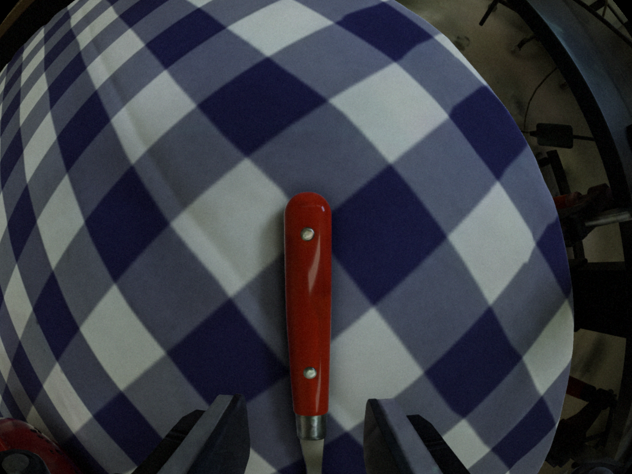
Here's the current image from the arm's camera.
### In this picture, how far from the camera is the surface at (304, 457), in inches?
Around 3.5 inches

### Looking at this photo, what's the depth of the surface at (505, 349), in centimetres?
Around 9.8 centimetres

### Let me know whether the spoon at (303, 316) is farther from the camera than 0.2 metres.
Nope

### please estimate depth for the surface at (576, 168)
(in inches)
Around 34.5 inches

